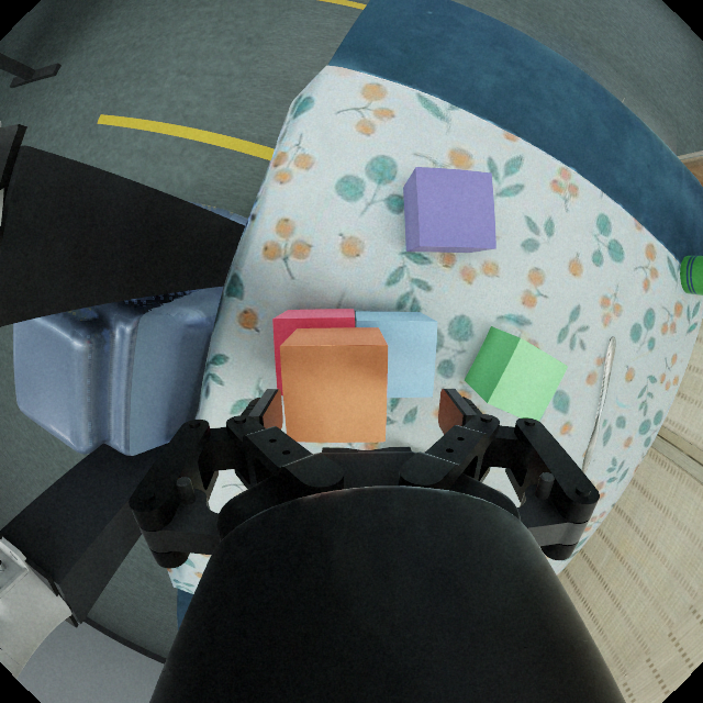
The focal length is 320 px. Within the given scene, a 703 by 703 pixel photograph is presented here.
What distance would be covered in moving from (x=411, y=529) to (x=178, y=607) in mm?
812

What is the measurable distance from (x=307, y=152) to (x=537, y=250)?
0.926ft

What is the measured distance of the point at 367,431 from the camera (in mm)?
219

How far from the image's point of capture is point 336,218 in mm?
316

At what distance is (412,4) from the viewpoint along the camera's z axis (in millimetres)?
241

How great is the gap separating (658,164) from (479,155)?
13.82 inches

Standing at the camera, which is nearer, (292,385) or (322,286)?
(292,385)

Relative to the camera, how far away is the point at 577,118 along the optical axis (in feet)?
0.91

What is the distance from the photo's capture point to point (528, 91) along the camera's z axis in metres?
0.27

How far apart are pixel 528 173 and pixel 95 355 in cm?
60.3

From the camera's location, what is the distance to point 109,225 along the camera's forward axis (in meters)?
0.25

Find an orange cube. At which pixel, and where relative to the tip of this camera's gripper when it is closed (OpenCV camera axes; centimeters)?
[353,406], offset (-0.4, 0.9, 4.0)

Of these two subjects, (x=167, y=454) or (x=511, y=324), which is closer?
(x=167, y=454)

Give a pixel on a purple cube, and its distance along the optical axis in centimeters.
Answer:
(443,193), 24.5 centimeters

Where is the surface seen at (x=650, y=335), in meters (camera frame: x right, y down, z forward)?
(0.459, -0.024, 0.344)

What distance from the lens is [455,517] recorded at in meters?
0.04

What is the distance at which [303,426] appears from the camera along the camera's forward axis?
21.8cm

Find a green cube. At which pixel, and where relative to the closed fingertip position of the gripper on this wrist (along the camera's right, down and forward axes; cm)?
(504, 356), offset (14.4, -2.3, 11.5)

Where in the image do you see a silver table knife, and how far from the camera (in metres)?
(599, 413), 0.366 metres

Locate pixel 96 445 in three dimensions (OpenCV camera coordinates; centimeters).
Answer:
(-40.4, 14.9, 38.4)

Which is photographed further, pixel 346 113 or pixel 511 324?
pixel 511 324
